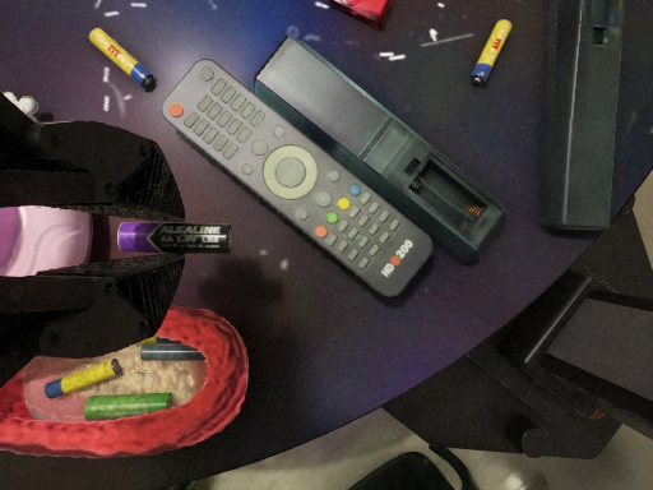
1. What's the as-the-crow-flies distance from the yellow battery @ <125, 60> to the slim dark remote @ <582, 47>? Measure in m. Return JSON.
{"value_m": 0.292}
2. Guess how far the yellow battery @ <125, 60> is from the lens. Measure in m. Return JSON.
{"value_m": 0.256}
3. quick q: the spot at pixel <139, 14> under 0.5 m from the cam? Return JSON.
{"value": true}
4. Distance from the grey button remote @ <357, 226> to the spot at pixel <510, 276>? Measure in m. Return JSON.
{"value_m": 0.122}
